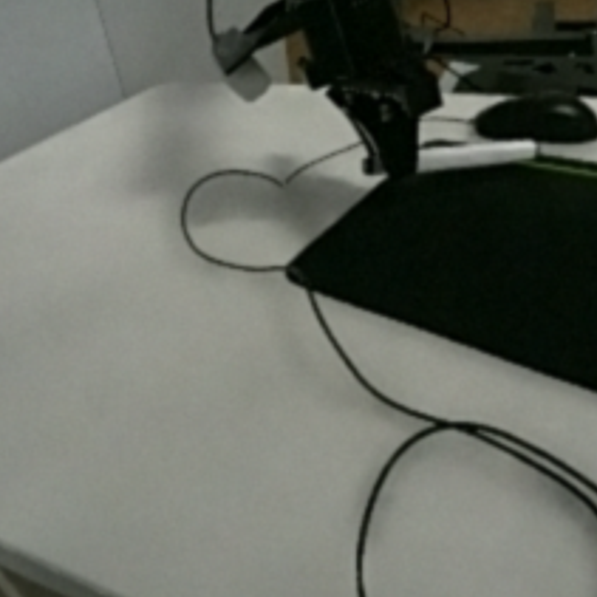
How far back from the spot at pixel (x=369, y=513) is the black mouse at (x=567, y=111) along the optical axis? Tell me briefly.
Roughly 8.0 inches farther from the camera.
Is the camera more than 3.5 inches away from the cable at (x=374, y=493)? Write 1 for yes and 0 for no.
1
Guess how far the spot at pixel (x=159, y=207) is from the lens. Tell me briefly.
About 16.8 inches.
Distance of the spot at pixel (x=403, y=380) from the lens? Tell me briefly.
Around 10.2 inches.
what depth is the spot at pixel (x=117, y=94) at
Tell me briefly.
Approximately 28.6 inches.
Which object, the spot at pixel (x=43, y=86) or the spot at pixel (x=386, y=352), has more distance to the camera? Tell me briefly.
The spot at pixel (x=43, y=86).
